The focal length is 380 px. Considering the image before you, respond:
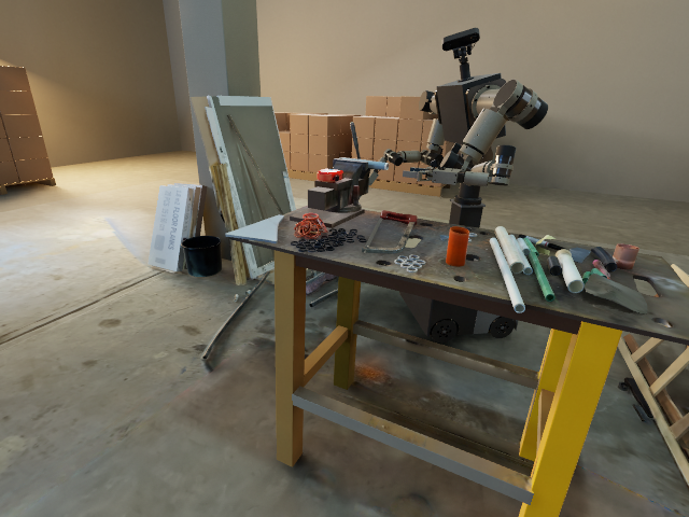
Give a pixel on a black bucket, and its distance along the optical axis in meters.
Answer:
(199,257), 2.617 meters

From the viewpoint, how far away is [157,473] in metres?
1.293

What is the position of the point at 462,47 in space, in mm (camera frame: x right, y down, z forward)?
(513, -916, 1654)

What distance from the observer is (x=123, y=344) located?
1.956 m

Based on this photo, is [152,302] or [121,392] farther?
[152,302]

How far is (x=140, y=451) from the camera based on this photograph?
1.370 metres

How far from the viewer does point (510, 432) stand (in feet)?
4.848

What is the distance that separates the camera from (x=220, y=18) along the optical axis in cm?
231.4

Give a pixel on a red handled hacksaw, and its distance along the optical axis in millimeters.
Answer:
(398, 218), 1347 millimeters

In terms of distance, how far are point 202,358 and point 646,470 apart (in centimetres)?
185.1

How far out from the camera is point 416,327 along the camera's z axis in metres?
2.139

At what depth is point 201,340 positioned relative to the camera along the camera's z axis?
1.993 meters

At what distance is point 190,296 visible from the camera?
7.958 feet

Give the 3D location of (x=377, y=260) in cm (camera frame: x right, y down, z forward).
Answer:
(8.7, 0.4, 100.1)

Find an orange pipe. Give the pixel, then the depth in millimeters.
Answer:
(458, 235), 944 millimeters

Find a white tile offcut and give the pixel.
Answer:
(262, 233)

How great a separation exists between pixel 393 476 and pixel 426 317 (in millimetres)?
832

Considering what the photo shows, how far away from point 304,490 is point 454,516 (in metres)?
0.480

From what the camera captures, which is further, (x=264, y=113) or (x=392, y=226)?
(x=264, y=113)

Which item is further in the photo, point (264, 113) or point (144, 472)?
point (264, 113)

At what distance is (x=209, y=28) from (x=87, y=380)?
6.933 ft
